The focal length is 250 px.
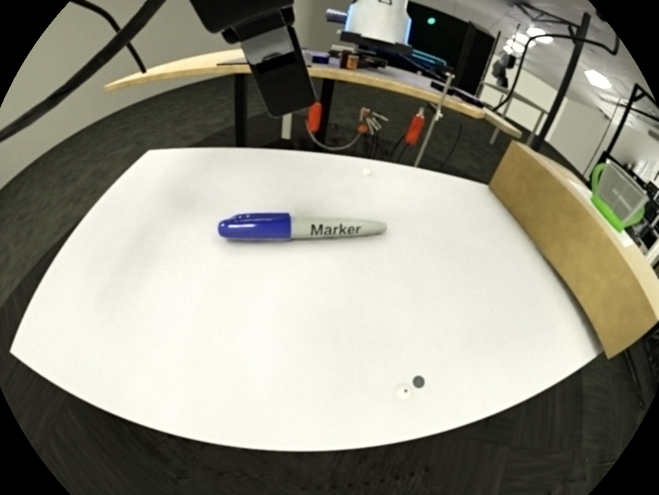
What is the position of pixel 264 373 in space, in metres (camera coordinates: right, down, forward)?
(-0.035, 0.067, 0.117)

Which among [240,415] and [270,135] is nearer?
[240,415]

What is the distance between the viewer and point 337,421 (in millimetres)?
105

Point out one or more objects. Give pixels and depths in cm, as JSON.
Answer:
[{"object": "brown box", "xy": [598, 287], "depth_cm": 14.7}, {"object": "clear cup", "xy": [603, 198], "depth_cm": 17.5}, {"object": "marker", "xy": [362, 227], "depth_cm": 19.1}]

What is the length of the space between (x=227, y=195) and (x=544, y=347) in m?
0.32

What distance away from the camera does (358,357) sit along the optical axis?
5.19 inches

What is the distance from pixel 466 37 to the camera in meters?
0.68

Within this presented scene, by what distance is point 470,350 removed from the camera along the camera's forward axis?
5.54 inches

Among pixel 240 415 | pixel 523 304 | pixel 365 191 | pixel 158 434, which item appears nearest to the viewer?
pixel 240 415

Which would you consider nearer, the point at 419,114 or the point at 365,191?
the point at 365,191

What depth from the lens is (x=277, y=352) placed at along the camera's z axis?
127 millimetres

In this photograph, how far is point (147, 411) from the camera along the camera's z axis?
0.281 feet

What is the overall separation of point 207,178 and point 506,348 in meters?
0.31

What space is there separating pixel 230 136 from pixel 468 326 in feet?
6.81

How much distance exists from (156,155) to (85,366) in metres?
0.27

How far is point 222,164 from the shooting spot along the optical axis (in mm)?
250

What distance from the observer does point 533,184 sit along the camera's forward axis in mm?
236

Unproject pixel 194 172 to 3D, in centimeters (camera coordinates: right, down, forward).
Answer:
(-14.7, -8.2, 23.3)
